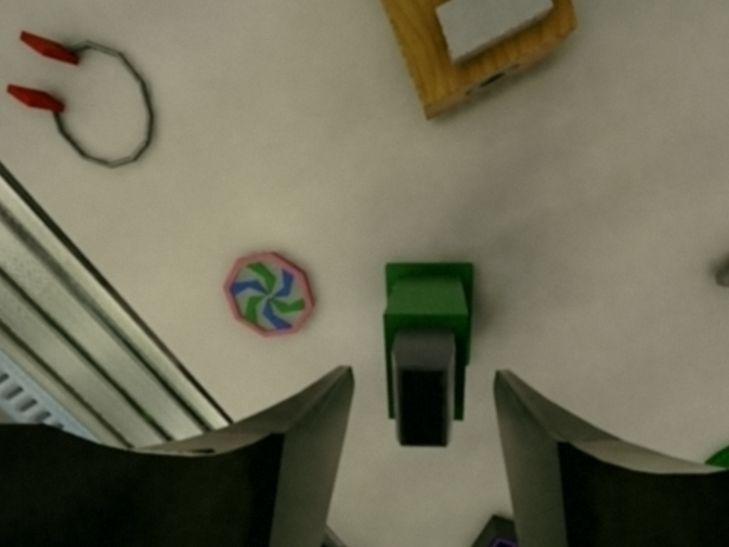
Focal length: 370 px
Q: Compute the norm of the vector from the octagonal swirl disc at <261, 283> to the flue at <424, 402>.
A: ~112 millimeters
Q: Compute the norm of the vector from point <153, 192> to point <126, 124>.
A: ~31 millimeters
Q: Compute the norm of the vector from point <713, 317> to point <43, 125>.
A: ~351 millimeters
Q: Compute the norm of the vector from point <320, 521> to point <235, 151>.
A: ~169 millimeters
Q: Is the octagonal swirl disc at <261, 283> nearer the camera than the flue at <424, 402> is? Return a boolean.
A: false
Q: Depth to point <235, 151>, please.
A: 201 millimeters, roughly.
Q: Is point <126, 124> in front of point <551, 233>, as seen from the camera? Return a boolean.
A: false
